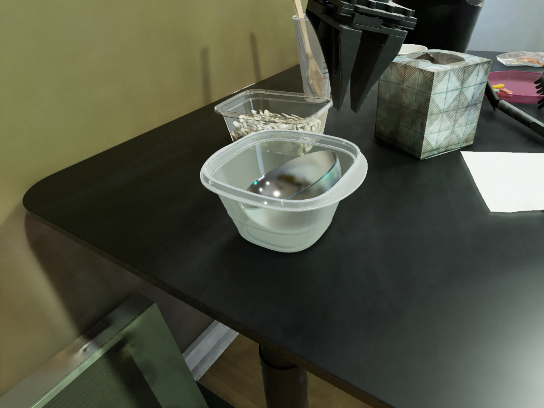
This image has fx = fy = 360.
**I need to know which is nearer the camera, the flat white napkin @ [520, 185] or the clear plastic packet @ [529, 59].**
flat white napkin

**Estimate the distance between the camera and the translucent plastic bowl @ [259, 215]. In mm, please. Leave out the unit.**
363

**Tell me how far into the scene the spot at [111, 127] sits, measured from the camera. In mm, please. Leave out the unit.**
682

**Is it the spot at [236, 42] or the spot at [188, 177] that's farther from the camera?**
spot at [236, 42]

**Depth estimate for the patterned tissue box @ [440, 86], please. In mm, please. Leave out the unit.**
498

